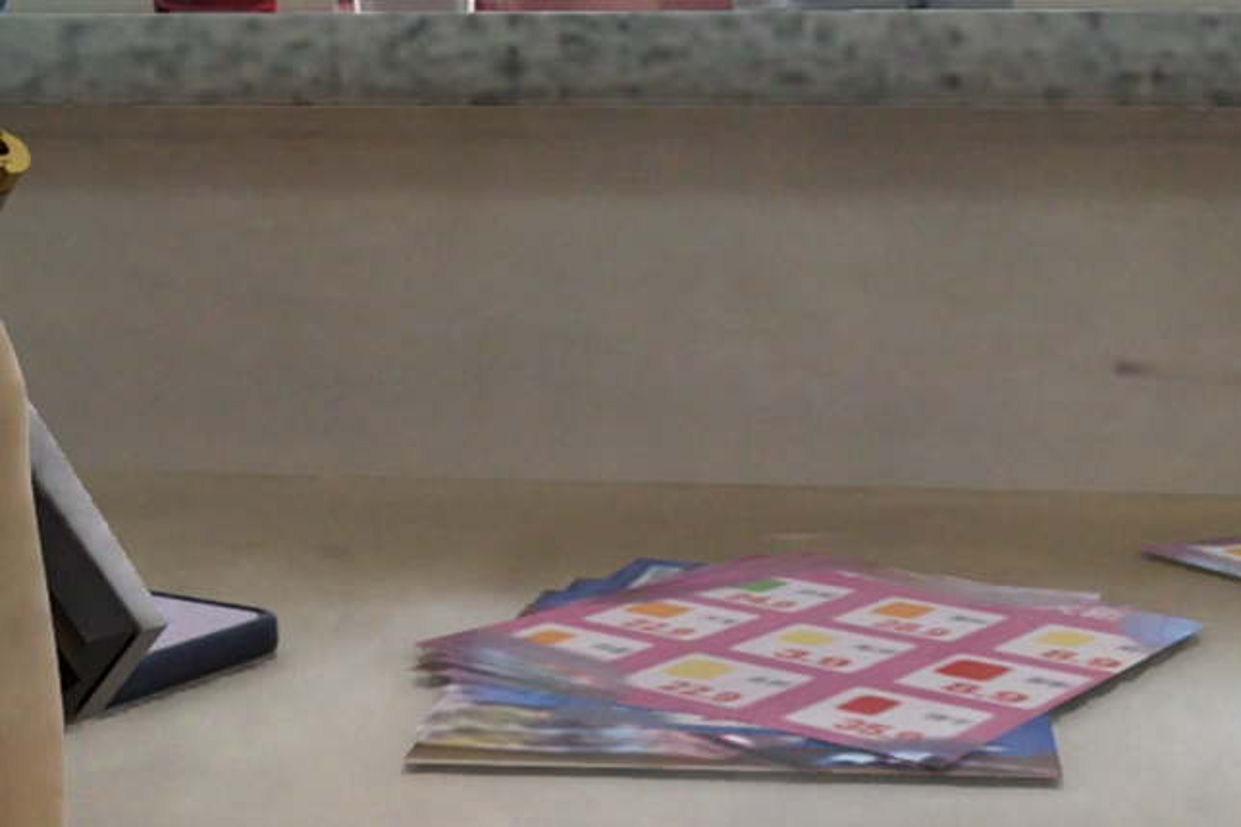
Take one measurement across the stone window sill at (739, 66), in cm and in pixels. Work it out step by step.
True span ≈ 3.2 cm
Endpoints: (739, 12), (739, 107)
Span in pixels = 107 - 12 = 95 px
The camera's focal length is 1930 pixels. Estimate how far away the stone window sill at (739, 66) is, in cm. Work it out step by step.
Depth = focal length * true span / span in pixels = 1930 * 3.2 / 95 = 65.0 cm
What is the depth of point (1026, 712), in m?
0.42
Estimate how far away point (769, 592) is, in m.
0.52
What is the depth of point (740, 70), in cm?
65.8
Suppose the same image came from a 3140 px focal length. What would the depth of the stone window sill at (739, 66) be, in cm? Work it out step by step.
Depth = focal length * true span / span in pixels = 3140 * 3.2 / 95 = 105.8 cm
